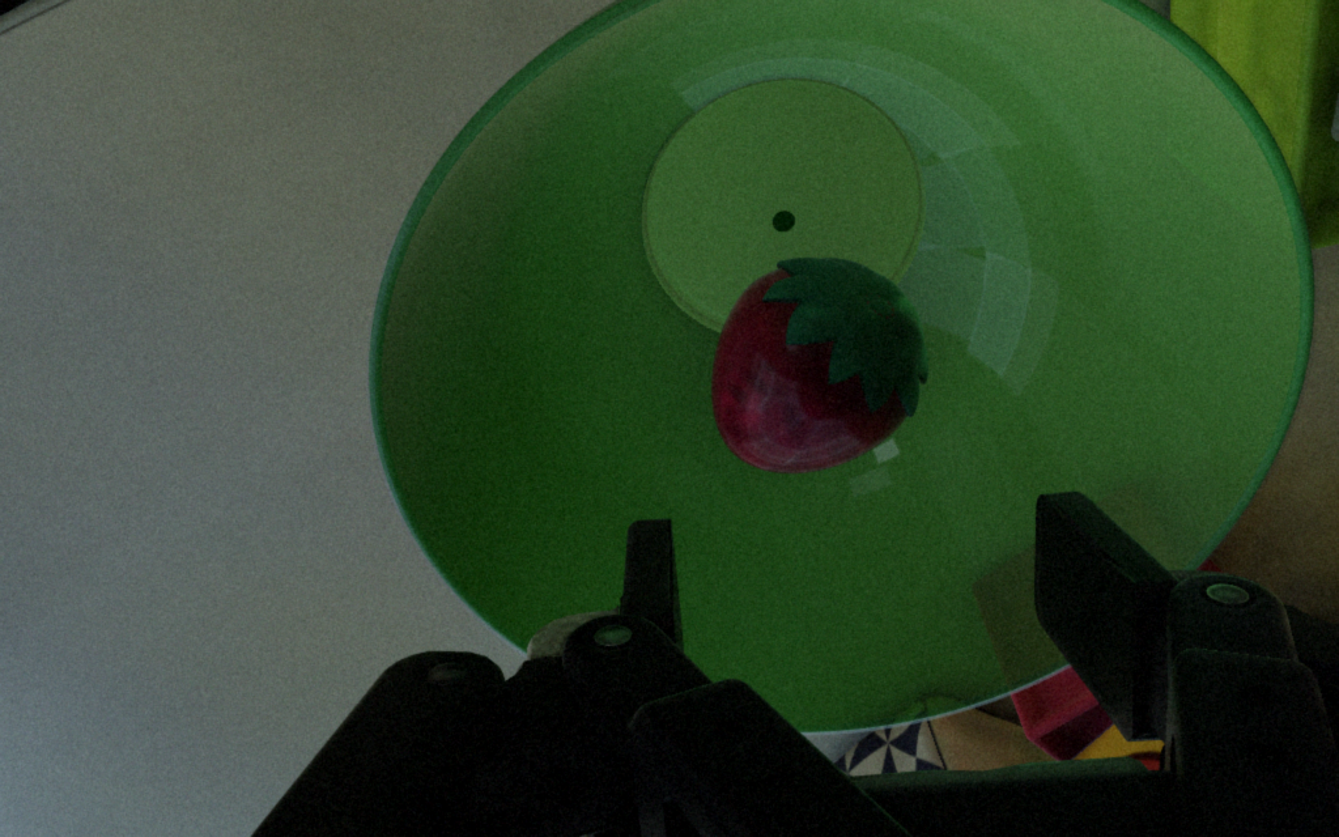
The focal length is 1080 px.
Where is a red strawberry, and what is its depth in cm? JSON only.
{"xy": [777, 407], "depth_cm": 22.3}
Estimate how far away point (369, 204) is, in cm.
24.4
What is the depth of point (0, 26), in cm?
22.0
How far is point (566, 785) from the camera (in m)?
0.121
